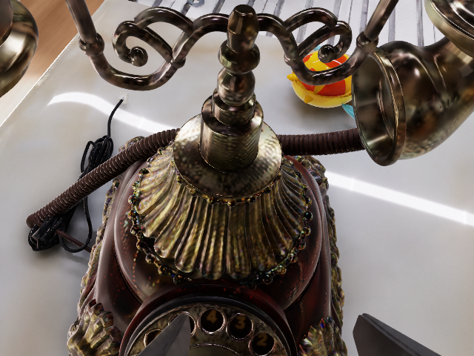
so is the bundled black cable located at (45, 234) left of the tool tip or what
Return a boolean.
True
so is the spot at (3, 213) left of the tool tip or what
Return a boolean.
True
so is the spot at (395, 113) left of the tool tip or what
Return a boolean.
False
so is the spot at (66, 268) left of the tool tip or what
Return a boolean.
True
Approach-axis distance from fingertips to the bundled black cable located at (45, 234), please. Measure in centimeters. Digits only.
12.6
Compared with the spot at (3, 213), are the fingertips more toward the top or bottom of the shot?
Bottom
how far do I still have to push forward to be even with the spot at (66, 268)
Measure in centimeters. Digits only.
11.4
